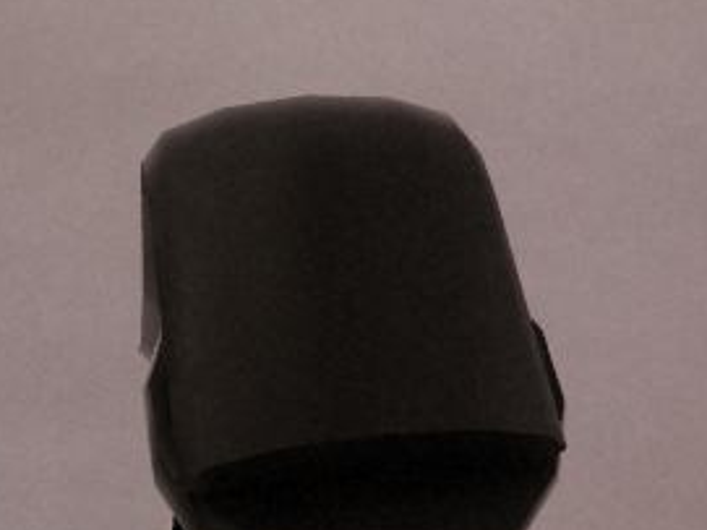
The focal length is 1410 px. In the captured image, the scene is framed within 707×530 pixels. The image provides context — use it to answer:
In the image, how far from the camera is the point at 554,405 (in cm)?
3.1

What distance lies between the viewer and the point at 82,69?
1.154 feet

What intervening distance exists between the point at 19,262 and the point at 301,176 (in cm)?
35.5

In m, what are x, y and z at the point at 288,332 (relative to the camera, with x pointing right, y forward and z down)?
(-0.001, 0.030, 0.001)

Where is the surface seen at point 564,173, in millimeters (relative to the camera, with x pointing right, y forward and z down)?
(54, 364, -23)

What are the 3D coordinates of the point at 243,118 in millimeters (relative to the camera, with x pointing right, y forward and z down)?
(-3, 34, -4)

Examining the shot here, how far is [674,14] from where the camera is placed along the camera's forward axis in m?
0.346

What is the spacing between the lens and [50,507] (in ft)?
1.358

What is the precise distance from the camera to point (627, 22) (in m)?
0.346

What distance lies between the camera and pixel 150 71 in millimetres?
352

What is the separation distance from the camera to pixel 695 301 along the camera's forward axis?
1.251ft

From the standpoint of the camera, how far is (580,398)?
1.297 ft

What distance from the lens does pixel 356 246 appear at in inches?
1.24
